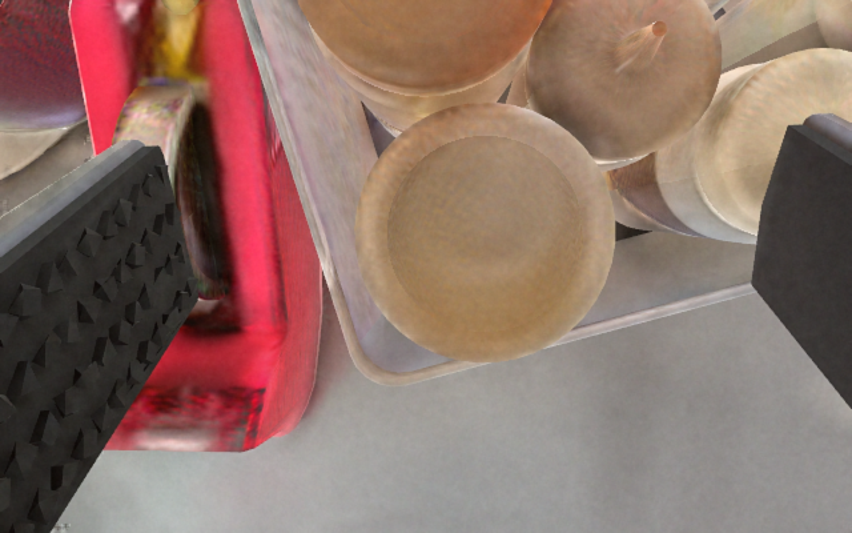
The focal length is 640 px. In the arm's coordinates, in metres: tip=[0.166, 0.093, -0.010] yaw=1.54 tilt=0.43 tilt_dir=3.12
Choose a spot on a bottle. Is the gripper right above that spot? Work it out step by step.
Bottle: at (489, 280)
Spot straight below the gripper: (464, 215)
Offset right in the picture ≈ 0.005 m
Offset up in the picture ≈ -0.016 m
Picture right, in the arm's axes = (cos(yaw), sin(yaw)) = (cos(1.54), sin(1.54)) = (0.031, 1.000)
Picture up, in the arm's axes = (-sin(yaw), cos(yaw)) = (-1.000, 0.031)
Move = offset right * picture right + offset up * picture up = 0.005 * (0.031, 1.000) + (-0.016) * (-1.000, 0.031) = (0.016, 0.005) m
Target = tip + move = (0.166, 0.093) + (0.016, 0.005) = (0.182, 0.098) m
Distance to move = sqrt(0.016^2 + 0.005^2) = 0.017 m
Lined up (within 0.02 m)? 0.017 < 0.02, so yes
